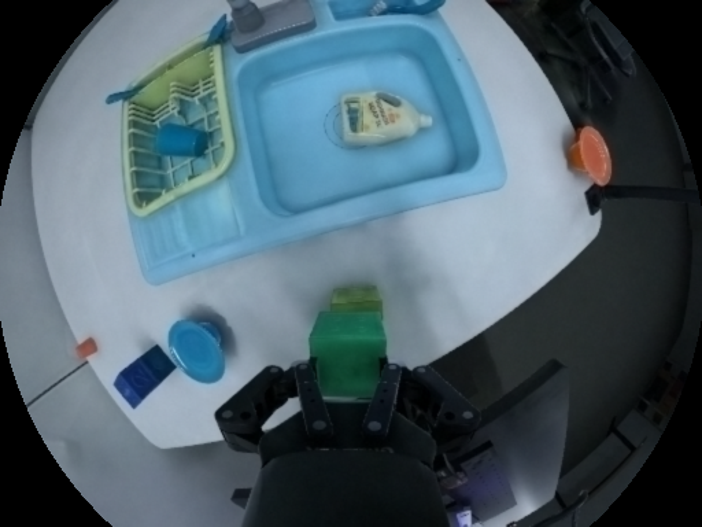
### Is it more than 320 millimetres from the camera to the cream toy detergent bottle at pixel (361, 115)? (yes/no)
no

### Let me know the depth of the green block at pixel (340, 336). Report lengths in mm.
164 millimetres

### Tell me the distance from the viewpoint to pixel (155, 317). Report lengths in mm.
312 millimetres

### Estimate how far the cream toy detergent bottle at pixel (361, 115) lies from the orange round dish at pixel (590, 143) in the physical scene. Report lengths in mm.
374 millimetres

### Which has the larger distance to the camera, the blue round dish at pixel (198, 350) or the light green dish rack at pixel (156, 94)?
the blue round dish

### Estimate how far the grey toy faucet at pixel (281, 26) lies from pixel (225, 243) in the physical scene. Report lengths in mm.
210 millimetres

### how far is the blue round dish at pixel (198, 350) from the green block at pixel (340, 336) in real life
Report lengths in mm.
238 millimetres

